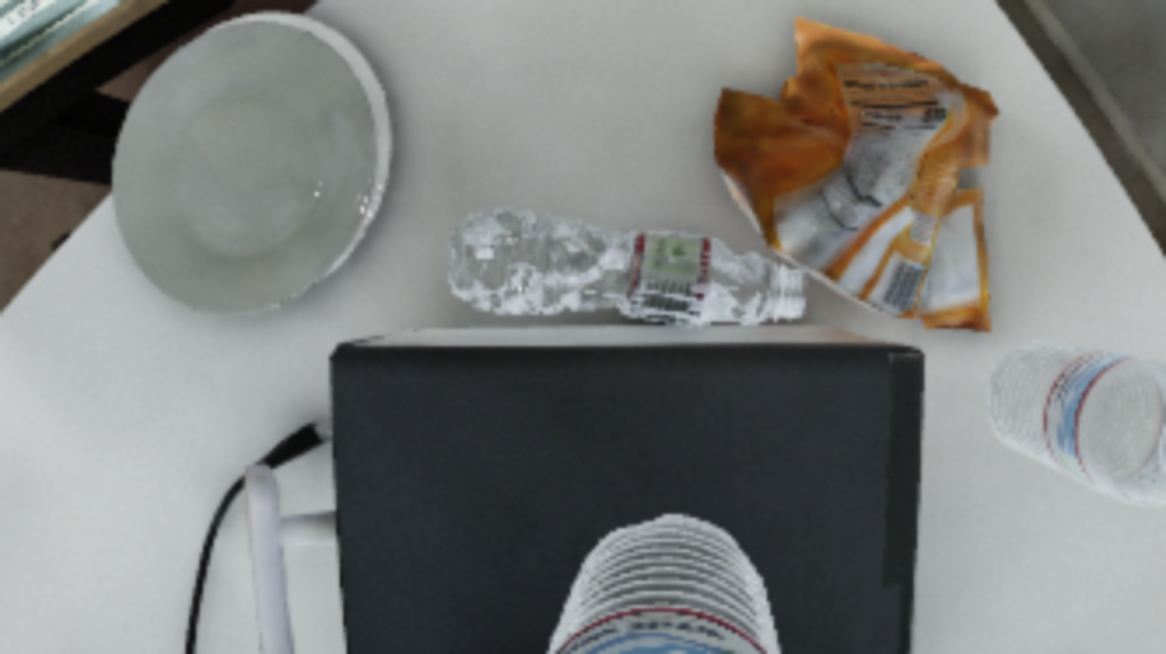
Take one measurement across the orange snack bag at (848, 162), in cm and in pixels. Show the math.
Physical size ~ 15.3 cm
Endpoints: (718, 109), (983, 218)
Size in pixels = sqrt((983 - 718)**2 + (218 - 109)**2) = 287 px
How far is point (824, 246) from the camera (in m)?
0.416
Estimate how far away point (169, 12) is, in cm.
59.1
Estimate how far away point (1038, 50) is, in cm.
119.8
